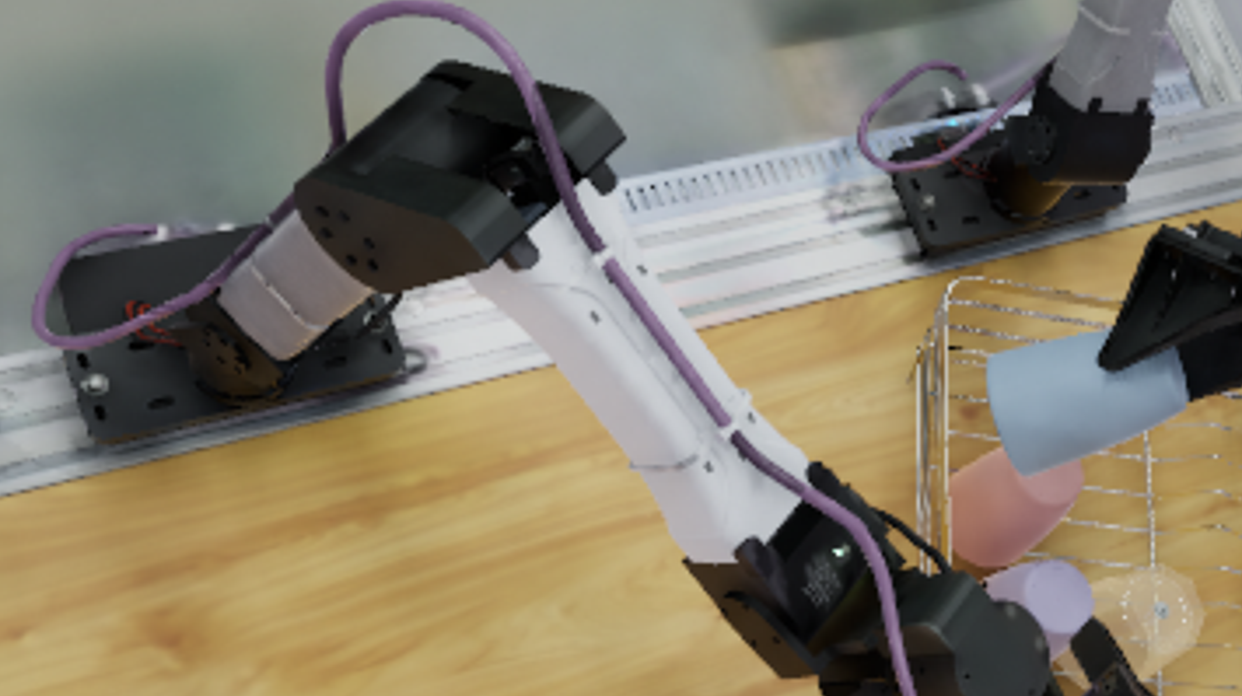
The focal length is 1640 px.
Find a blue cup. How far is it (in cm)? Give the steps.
Pixel: (1058, 400)
Edges: (994, 419), (1182, 372)
Span in the image = √((1182 − 994)² + (419 − 372)²) = 194 px
True span ≈ 11.6 cm
Distance from the camera = focal length × true span / span in the image = 1640 × 11.6 / 194 = 98.1 cm
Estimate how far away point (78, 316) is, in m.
1.025
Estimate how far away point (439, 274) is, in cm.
69.4
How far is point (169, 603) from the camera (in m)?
1.019
